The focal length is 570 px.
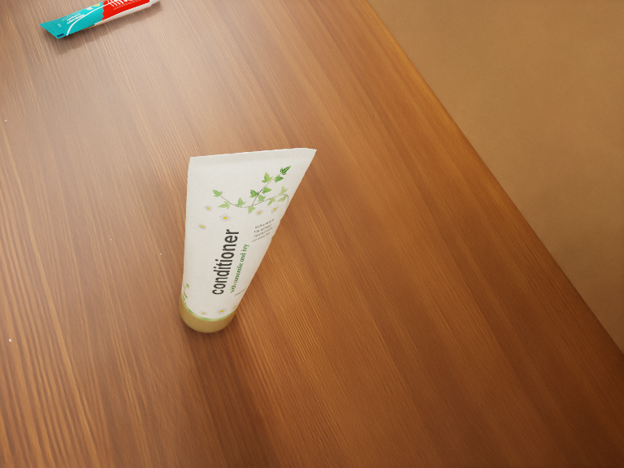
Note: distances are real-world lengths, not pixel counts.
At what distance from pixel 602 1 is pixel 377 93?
0.266m

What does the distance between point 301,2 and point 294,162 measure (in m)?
0.500

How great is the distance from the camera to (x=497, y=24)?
0.634 metres

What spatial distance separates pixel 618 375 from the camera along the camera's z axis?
1.914 feet

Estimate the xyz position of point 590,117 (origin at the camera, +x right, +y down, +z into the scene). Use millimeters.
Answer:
(276, -116, 567)

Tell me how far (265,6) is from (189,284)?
0.459 m

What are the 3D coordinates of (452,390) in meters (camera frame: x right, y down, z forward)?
(0.128, 0.142, 0.520)

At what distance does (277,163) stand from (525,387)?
14.02 inches

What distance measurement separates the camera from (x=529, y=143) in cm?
63.7

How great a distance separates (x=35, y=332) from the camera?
1.456 feet

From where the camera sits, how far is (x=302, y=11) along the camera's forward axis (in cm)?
75.8

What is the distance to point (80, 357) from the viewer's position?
443 mm

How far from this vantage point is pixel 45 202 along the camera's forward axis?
1.656 feet

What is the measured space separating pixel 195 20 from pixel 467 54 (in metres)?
0.329

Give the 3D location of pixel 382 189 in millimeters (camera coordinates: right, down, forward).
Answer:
(77, -49, 628)

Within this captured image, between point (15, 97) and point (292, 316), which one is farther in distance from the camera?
point (15, 97)

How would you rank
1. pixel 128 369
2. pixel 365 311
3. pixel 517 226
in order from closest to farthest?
pixel 128 369 < pixel 365 311 < pixel 517 226

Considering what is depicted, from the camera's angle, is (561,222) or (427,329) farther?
(561,222)

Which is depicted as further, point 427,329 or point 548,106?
point 548,106

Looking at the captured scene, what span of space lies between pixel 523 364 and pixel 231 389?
0.945 ft

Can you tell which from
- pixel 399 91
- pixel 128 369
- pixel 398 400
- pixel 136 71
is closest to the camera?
pixel 128 369

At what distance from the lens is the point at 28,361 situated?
1.414ft

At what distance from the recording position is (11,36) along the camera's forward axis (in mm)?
595
